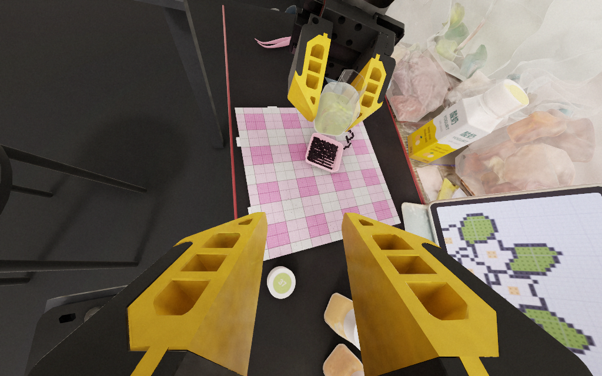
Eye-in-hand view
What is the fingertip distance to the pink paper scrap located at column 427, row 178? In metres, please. Around 0.320 m to the pink paper scrap located at column 427, row 178.
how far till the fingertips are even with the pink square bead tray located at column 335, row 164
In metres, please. The pink square bead tray located at column 335, row 164: 0.160 m.
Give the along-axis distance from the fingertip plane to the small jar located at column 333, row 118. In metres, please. About 0.095 m along the axis.
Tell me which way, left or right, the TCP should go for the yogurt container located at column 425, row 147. That's right.
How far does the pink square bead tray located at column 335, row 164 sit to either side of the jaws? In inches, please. For the pink square bead tray located at column 335, row 164: 2.0 in right.
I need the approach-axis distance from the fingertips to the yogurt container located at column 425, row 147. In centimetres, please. 20.6 cm from the fingertips.
